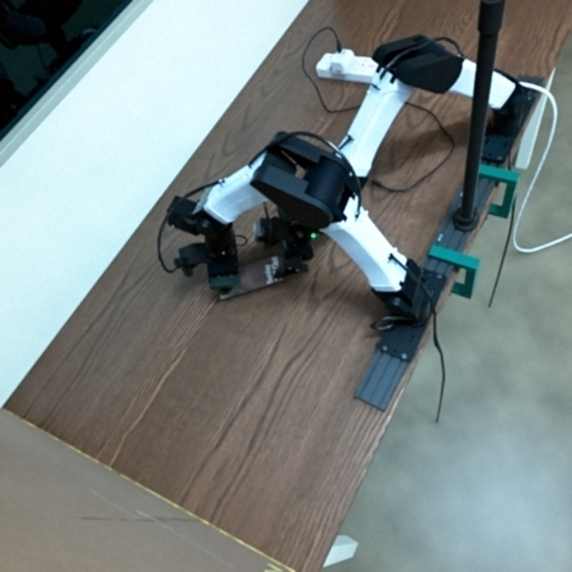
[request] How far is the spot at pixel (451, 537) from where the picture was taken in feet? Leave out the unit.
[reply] 4.4
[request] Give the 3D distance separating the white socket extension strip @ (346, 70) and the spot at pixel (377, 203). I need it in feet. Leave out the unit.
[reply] 1.5
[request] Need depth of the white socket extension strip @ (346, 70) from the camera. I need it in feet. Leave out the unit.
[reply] 4.1
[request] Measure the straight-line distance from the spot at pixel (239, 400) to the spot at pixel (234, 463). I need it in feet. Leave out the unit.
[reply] 0.4
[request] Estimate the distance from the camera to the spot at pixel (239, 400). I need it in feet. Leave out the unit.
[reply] 3.0
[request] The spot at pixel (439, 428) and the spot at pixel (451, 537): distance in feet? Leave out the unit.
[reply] 1.0
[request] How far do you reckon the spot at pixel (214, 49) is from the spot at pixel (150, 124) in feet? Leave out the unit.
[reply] 1.0
